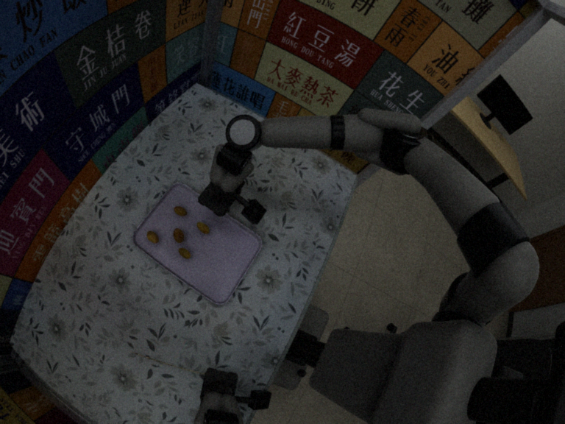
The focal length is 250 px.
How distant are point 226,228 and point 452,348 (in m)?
0.578

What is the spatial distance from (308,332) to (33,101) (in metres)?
1.342

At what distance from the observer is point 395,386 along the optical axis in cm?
25.1

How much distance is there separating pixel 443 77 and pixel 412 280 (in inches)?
63.86

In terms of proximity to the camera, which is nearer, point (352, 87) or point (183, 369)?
point (183, 369)

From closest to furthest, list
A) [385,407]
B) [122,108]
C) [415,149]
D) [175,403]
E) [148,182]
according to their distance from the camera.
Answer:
1. [385,407]
2. [415,149]
3. [175,403]
4. [122,108]
5. [148,182]

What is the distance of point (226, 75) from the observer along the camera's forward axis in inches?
31.43

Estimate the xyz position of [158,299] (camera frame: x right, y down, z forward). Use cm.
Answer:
(-31.0, 22.0, 53.7)

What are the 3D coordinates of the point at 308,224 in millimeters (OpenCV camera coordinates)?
(78, 39, 737)

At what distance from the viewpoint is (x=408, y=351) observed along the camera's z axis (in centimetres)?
27.4

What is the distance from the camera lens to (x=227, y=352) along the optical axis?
54.2cm

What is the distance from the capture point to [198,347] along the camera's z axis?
0.526m

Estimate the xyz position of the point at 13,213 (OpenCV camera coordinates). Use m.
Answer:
(-0.578, 0.002, 0.302)

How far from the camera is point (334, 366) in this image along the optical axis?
0.451 m

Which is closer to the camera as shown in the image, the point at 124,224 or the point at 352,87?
the point at 124,224

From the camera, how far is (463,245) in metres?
0.243

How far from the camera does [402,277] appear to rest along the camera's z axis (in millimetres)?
1682

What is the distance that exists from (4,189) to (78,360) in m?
0.451

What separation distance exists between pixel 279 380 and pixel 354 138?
1145 mm

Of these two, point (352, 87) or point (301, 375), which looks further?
point (301, 375)

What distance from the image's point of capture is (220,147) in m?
0.453

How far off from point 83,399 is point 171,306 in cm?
39.9

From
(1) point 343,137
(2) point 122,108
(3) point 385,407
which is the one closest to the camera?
(3) point 385,407
